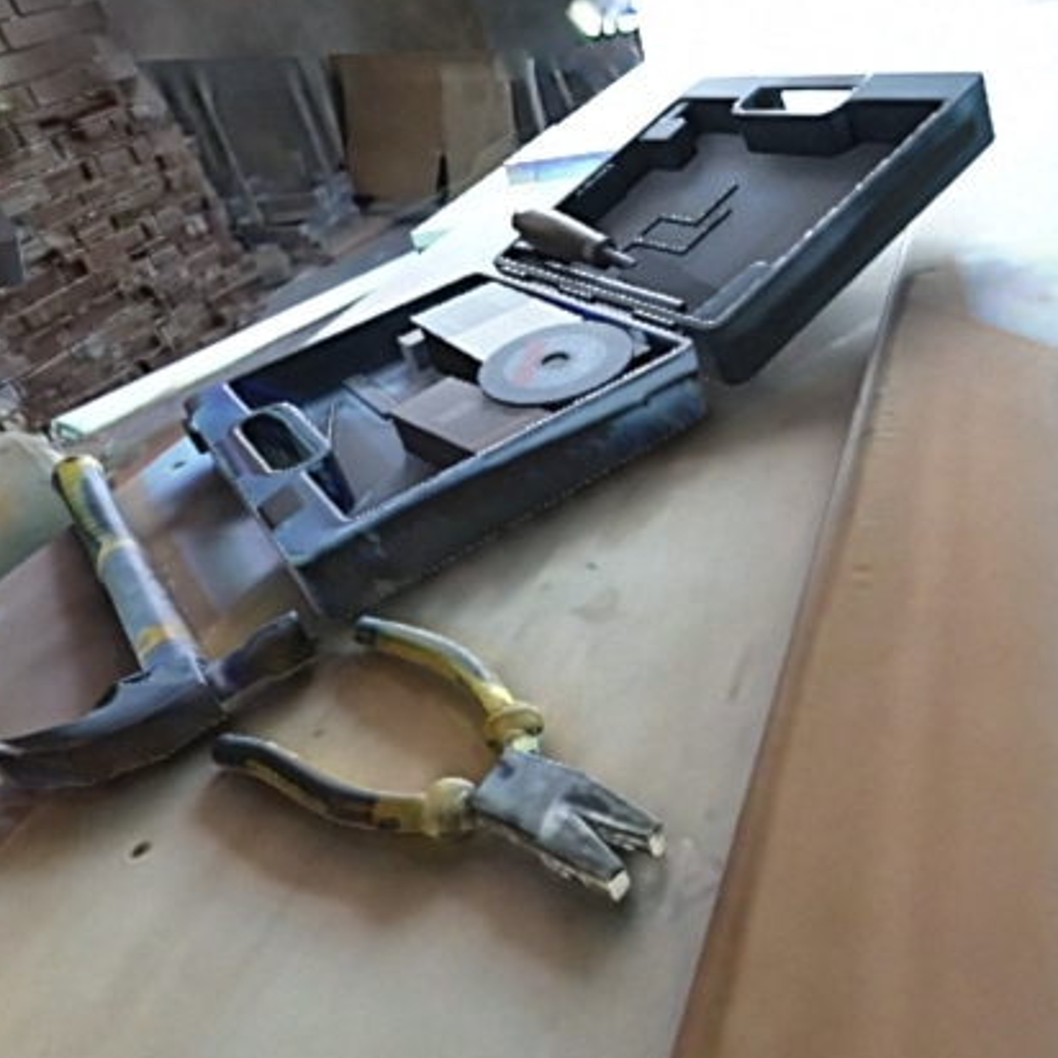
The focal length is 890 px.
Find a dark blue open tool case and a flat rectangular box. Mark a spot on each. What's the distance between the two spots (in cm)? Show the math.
Dark blue open tool case: at (738, 199), depth: about 60.3 cm
Flat rectangular box: at (512, 312), depth: about 56.7 cm
Gap in the image plane: about 17.3 cm
Depth gap = 60.3 - 56.7 = 3.6 cm
Distance = sqrt(gap in the image plane^2 + depth gap^2) = sqrt(17.3^2 + 3.6^2) = 17.7 cm
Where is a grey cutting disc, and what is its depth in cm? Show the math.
Location: (602, 365)
Edges: (480, 384), (634, 346)
Span in the image = sqrt((634 - 480)^2 + (384 - 346)^2) = 159 px
True span: about 8.7 cm
Distance from the camera = focal length * true span / span in the image = 890 * 8.7 / 159 = 48.7 cm
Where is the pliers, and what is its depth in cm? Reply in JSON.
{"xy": [558, 823], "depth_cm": 27.5}
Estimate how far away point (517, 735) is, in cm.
30.7
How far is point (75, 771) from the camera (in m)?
0.350
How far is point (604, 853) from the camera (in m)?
0.262
